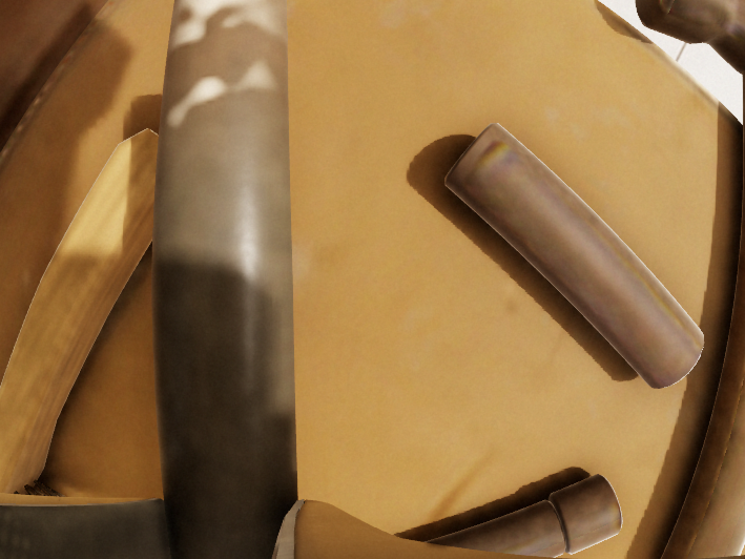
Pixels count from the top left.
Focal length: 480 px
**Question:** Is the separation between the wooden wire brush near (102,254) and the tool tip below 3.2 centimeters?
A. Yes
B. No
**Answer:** B

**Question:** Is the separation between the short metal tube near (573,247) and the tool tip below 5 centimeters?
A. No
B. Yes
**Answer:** A

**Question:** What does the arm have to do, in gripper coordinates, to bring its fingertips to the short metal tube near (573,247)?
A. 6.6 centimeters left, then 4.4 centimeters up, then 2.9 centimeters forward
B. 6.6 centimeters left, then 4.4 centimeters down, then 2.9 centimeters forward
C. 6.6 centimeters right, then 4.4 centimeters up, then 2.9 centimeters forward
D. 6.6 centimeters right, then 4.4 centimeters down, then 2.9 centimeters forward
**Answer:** C

